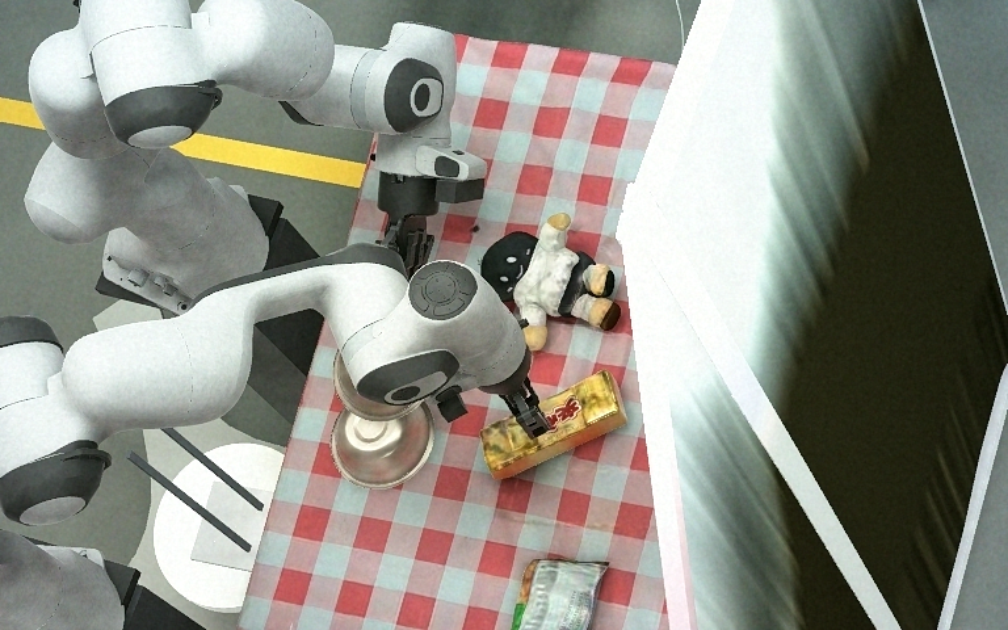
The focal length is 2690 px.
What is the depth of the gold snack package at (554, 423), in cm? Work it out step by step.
Physical span ≈ 17.6 cm
Edge pixels: (484, 456), (620, 394)
Apparent span = √((620 − 484)² + (456 − 394)²) = 149 px
Distance = focal length × physical span ÷ apparent span = 2690 × 17.6 ÷ 149 = 317.7 cm
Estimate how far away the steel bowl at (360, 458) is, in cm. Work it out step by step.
Physical span ≈ 13.0 cm
Edge pixels: (330, 451), (432, 442)
Apparent span = √((432 − 330)² + (451 − 442)²) = 102 px
Distance = focal length × physical span ÷ apparent span = 2690 × 13.0 ÷ 102 = 342.8 cm
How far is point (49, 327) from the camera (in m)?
2.74
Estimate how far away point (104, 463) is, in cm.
270.5
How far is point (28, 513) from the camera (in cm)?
266.8
